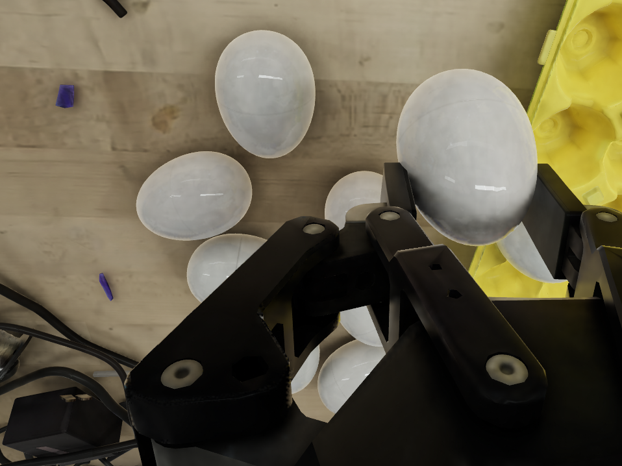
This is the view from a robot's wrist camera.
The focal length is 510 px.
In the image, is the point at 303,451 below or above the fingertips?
below
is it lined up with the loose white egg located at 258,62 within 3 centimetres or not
no
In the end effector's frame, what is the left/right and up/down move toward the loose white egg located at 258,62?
left by 7.8 centimetres, up by 3.2 centimetres
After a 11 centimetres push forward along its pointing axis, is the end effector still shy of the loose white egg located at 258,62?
no
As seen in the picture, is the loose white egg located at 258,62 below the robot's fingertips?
no
